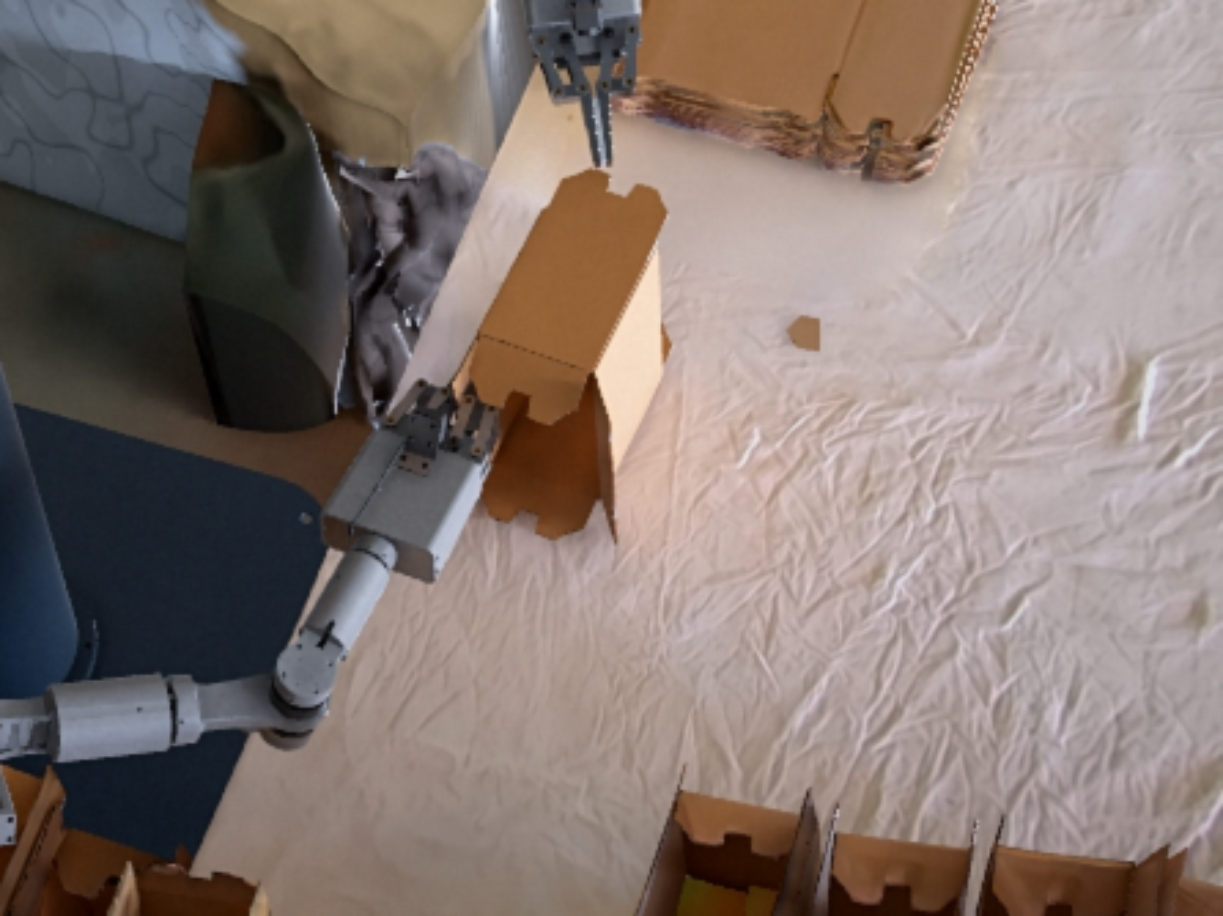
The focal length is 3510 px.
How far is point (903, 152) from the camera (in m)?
3.039
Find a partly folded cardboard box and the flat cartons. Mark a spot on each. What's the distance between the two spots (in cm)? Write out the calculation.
Partly folded cardboard box: pixel (555, 390), depth ≈ 277.1 cm
Flat cartons: pixel (906, 20), depth ≈ 311.4 cm
Difference across the image ≈ 44.3 cm
Depth difference = 311.4 - 277.1 = 34.3 cm
Distance = sqrt(difference across the image^2 + depth difference^2) = sqrt(44.3^2 + 34.3^2) = 56.0 cm
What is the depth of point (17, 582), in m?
3.180
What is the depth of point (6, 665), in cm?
326.1
